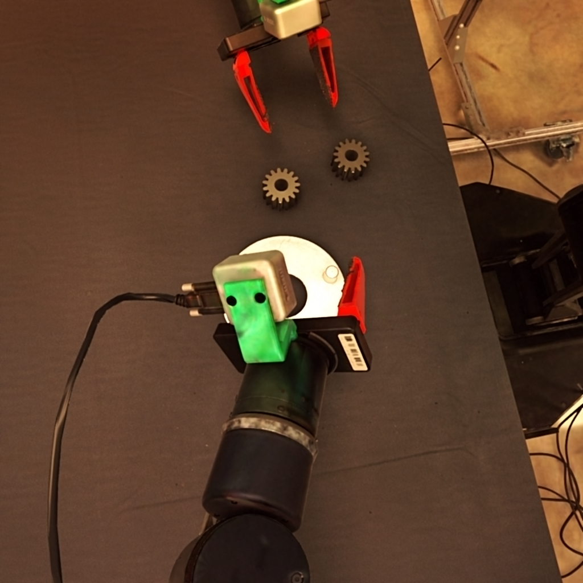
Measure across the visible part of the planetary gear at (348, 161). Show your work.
True size ≈ 4.4 cm
Endpoints: (342, 180), (355, 144)
Size in the image = √((355 − 342)² + (180 − 144)²) = 38 px
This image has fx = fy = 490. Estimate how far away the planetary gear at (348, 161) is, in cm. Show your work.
Distance from the camera = focal length × true size / size in the image = 490 × 4.4 / 38 = 56.7 cm
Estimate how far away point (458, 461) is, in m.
0.512
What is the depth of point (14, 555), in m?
0.471
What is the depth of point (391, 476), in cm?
50.5
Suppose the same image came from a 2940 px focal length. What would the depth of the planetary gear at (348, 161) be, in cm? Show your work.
Distance from the camera = focal length × true size / size in the image = 2940 × 4.4 / 38 = 340.4 cm
